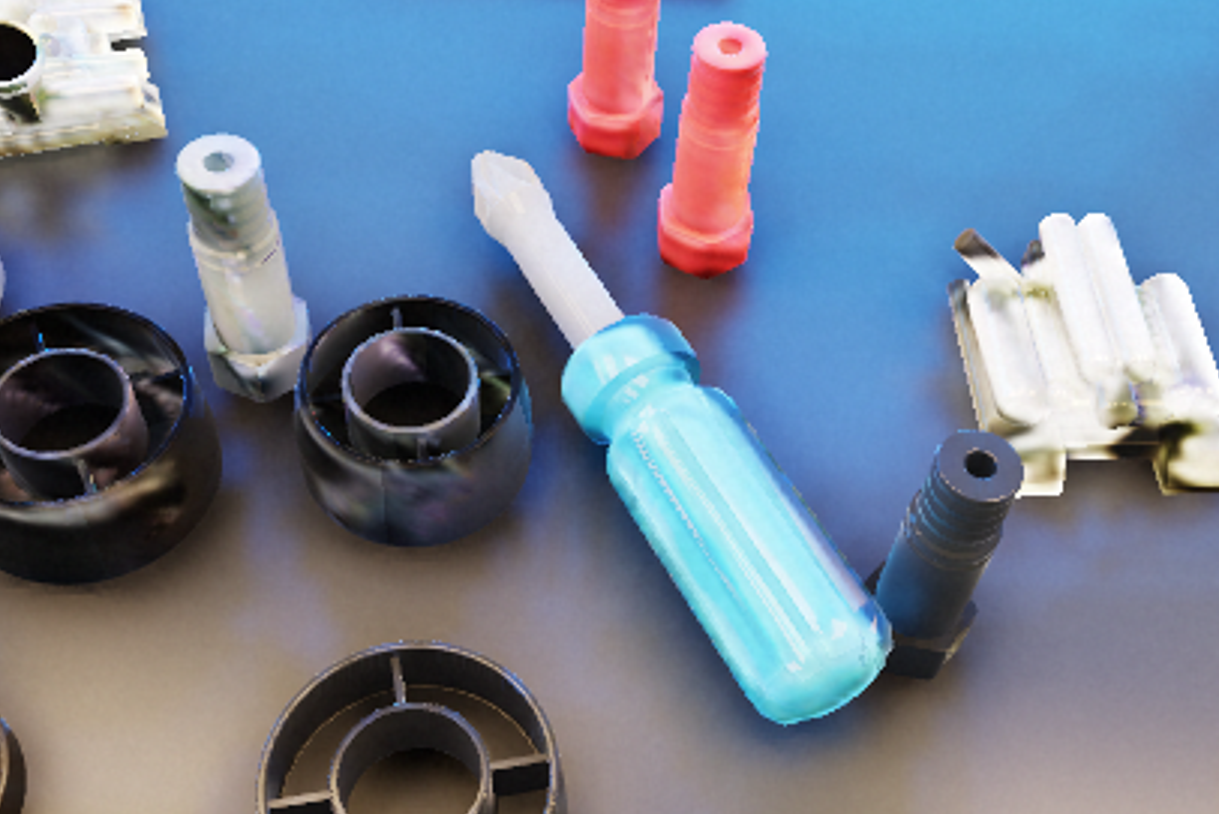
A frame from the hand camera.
The z-distance from the camera to the red bolt seen at [707, 184] is 286 mm.
The breadth of the red bolt seen at [707, 184] is about 15 mm.
Looking at the blue screwdriver seen at [788, 605] and the white engine block seen at [52, 94], the camera sits closer to the blue screwdriver.
The real-world distance between the white engine block seen at [52, 94] and the black wheel seen at [484, 716] is approximately 169 mm.
From where the picture was taken, the black wheel seen at [484, 716] is about 233 mm away.
